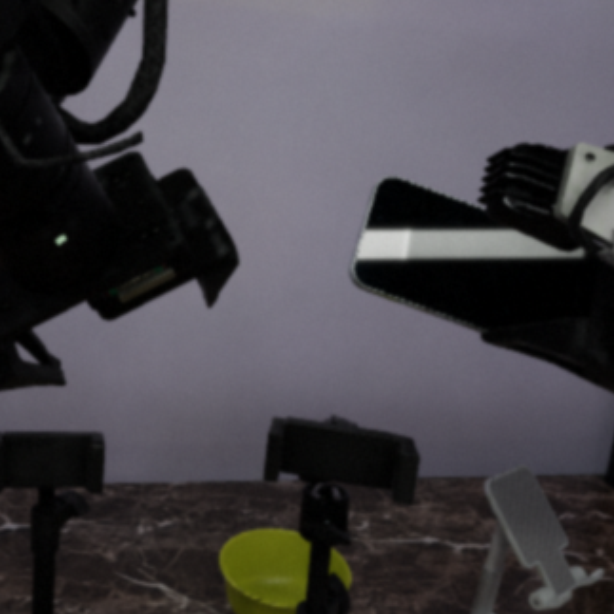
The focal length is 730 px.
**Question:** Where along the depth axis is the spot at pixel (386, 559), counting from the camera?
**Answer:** 0.773 m.

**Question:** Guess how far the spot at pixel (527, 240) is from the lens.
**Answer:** 0.457 m.

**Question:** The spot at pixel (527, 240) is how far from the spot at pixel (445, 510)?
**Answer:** 0.514 m.

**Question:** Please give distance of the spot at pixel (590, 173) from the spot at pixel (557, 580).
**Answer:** 0.378 m.

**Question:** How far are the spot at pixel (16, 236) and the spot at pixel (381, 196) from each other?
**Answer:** 0.231 m.

